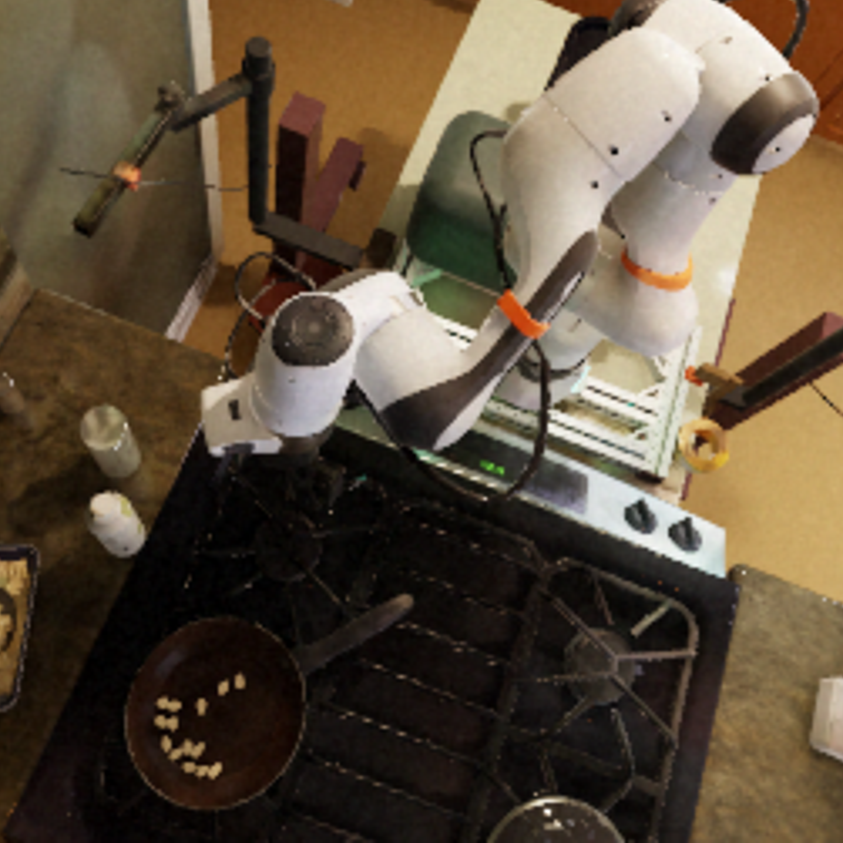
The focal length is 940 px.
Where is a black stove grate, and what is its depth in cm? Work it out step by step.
Pixel: (586, 760)
Opposite edges: (507, 696), (674, 740)
Apparent size = sqrt((674 - 507)^2 + (740 - 696)^2) = 173 px
Physical size ≈ 22.0 cm
Distance from the camera = focal length * physical size / apparent size = 940 * 22.0 / 173 = 119.5 cm
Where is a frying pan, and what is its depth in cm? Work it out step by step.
Pixel: (260, 717)
Opposite edges: (191, 624), (305, 712)
Apparent size = sqrt((305 - 191)^2 + (712 - 624)^2) = 144 px
Physical size ≈ 16.8 cm
Distance from the camera = focal length * physical size / apparent size = 940 * 16.8 / 144 = 109.7 cm
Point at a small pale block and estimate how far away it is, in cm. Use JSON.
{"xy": [837, 717], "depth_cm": 123.1}
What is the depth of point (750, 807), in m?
1.22
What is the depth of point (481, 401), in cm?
85.4
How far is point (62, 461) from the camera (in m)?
1.25
